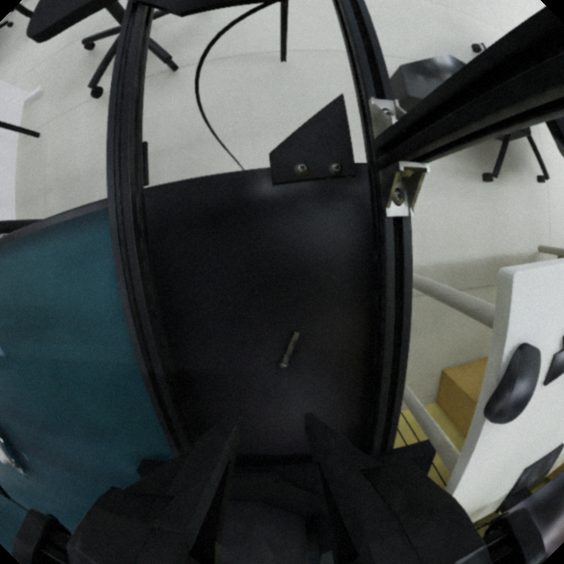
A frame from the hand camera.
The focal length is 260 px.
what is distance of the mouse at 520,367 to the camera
7.5 inches.
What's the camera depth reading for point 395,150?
Depth: 4.4 inches.
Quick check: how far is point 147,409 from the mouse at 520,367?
My estimate is 14.6 inches.
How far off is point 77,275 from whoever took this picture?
It's roughly 6.5 inches from the lens.
